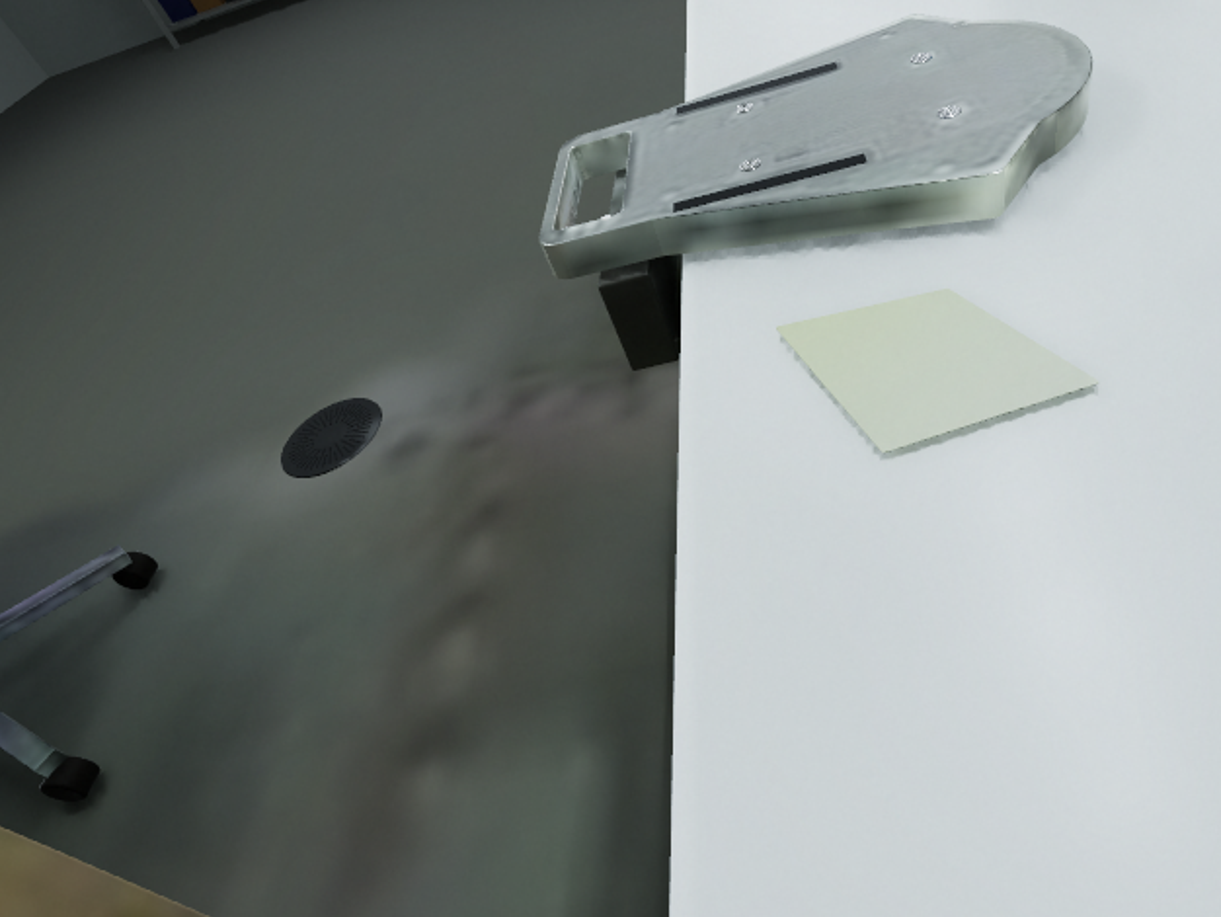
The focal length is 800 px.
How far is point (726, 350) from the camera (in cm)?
34.6
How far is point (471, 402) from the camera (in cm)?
152.9
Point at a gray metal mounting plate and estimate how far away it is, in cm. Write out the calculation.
Pixel: (779, 137)
Edge pixels: (559, 278), (1085, 43)
Size in the image = √((1085 - 559)² + (278 - 43)²) = 576 px
Real size ≈ 28.2 cm
Depth = focal length × real size / size in the image = 800 × 28.2 / 576 = 39.2 cm
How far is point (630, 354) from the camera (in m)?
0.444
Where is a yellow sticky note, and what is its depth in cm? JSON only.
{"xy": [954, 381], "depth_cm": 29.2}
